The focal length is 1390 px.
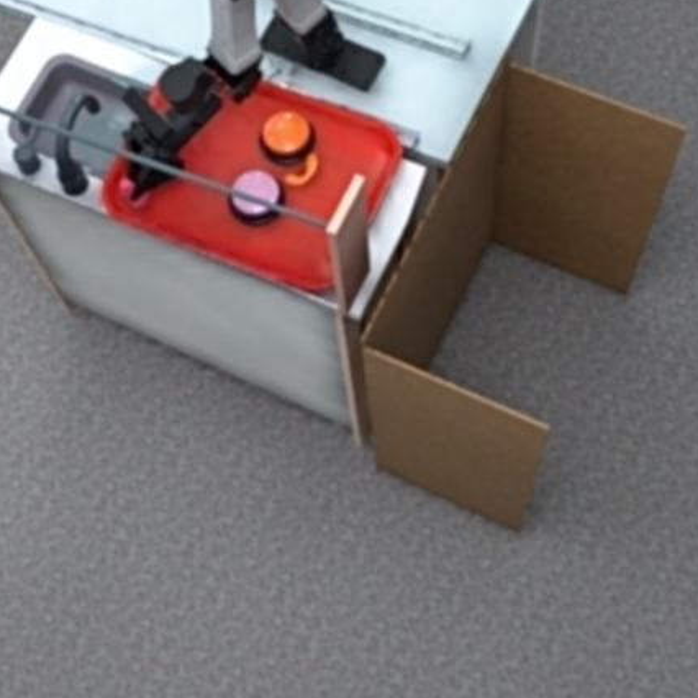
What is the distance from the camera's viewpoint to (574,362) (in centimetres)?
279.2

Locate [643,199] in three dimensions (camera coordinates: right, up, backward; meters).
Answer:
(0.508, 0.260, -2.453)

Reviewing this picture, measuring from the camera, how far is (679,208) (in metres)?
2.896

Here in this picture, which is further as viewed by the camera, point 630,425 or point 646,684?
point 630,425

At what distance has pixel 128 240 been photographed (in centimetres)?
225.8

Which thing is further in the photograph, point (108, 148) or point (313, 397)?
point (313, 397)

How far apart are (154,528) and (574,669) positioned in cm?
83.5

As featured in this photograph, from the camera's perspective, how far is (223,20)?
1904 mm

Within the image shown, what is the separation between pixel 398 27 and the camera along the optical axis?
7.273ft

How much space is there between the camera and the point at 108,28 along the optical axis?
7.367 ft

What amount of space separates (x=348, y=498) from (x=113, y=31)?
101.3 cm

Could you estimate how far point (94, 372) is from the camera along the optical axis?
283.4 centimetres

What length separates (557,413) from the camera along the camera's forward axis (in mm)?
2758

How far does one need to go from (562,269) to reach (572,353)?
7.05 inches

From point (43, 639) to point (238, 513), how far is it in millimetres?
446

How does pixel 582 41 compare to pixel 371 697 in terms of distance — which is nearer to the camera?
pixel 371 697

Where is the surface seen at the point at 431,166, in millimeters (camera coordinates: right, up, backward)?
(132, 293, -2244)
